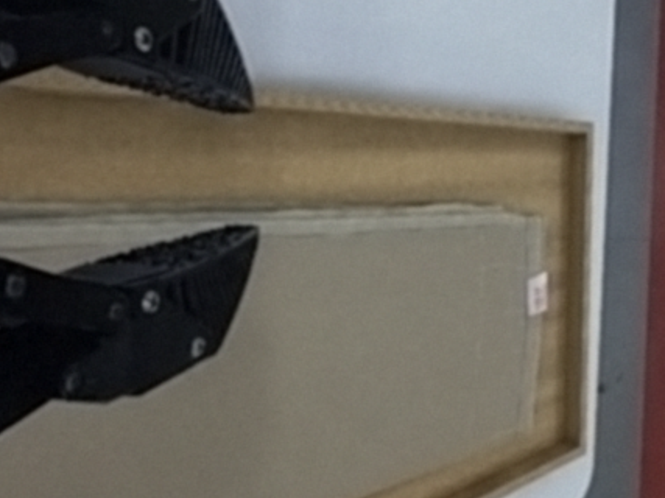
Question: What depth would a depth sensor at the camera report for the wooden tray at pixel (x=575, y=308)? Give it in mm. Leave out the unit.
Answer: 426

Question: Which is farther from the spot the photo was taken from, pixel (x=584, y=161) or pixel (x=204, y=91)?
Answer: pixel (x=584, y=161)

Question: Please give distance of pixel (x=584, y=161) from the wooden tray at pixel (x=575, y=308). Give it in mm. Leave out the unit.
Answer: 115

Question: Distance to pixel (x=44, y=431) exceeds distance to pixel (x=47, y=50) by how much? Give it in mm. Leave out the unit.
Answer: 149

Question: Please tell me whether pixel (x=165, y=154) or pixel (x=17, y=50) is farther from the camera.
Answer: pixel (x=165, y=154)

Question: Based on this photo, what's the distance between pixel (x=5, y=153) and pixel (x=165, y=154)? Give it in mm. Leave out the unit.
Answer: 57

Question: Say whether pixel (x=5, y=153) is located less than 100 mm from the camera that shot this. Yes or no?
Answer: no

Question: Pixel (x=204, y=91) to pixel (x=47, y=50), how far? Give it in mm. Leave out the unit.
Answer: 59

